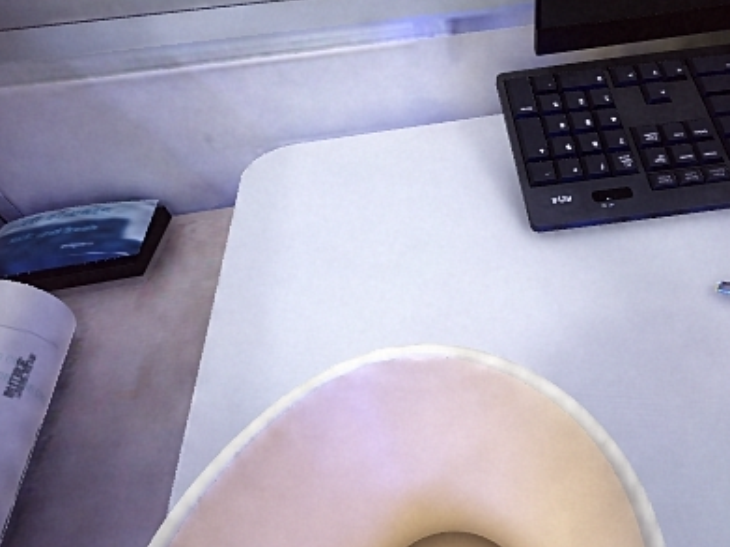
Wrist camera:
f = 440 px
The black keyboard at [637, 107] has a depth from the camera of 29.6 centimeters.
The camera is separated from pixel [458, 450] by 9.7 centimeters.
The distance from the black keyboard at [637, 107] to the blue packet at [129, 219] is 41.4 centimeters.
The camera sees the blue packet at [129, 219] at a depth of 44.2 centimeters.
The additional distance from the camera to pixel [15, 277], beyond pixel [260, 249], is 10.8 centimeters.
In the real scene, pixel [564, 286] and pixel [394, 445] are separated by 18.2 centimeters, point to point.
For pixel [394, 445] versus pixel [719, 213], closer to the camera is pixel [394, 445].
